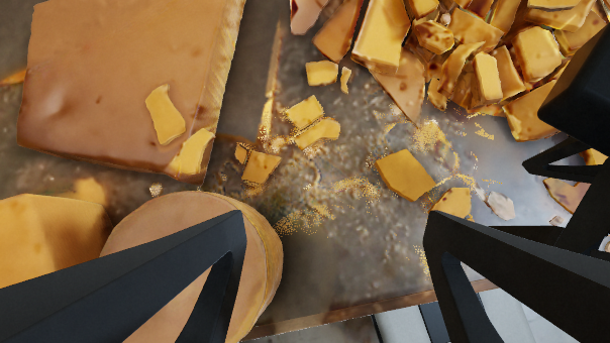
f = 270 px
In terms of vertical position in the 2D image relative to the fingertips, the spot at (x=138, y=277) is further down.
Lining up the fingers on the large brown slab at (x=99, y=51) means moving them 0.22 m left and 0.05 m up.
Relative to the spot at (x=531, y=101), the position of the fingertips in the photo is lower.
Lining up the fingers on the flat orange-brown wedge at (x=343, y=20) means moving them 0.02 m right and 0.08 m up.
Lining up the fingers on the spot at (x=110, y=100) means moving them 0.20 m left and 0.01 m up.
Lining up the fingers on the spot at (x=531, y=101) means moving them 0.21 m right and 0.00 m up.
